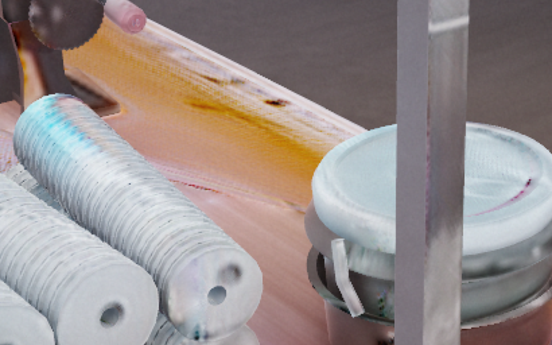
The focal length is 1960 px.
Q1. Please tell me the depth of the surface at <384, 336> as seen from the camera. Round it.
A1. Somewhere near 1.13 m.

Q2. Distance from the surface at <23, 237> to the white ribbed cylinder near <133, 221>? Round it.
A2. Estimated: 0.07 m.

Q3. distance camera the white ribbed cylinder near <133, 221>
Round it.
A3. It's 1.11 m away.

